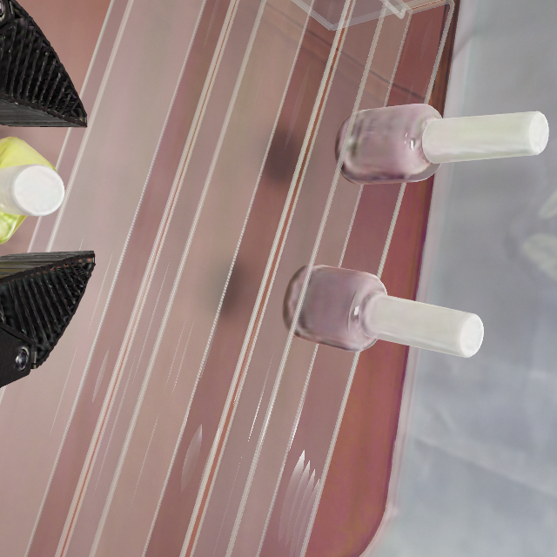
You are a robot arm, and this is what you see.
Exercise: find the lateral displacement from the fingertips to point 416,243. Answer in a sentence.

The side-to-side move that centers the gripper on point 416,243 is 142 mm right.

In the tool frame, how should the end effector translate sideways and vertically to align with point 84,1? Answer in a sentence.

The sideways and vertical offset from the gripper's axis to point 84,1 is 16 mm left and 78 mm up.

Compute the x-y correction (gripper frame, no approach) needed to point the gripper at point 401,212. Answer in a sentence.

The sideways and vertical offset from the gripper's axis to point 401,212 is 130 mm right and 14 mm down.

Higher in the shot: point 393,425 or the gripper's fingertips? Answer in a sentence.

In the shot, the gripper's fingertips appear higher than point 393,425.

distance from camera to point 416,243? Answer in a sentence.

Seen from the camera, point 416,243 lies at a depth of 401 mm.

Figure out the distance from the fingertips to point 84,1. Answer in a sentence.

The Euclidean distance from the gripper fingertips to point 84,1 is 104 mm.

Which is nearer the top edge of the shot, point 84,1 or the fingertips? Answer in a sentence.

Point 84,1 is closer to the top edge than the fingertips.

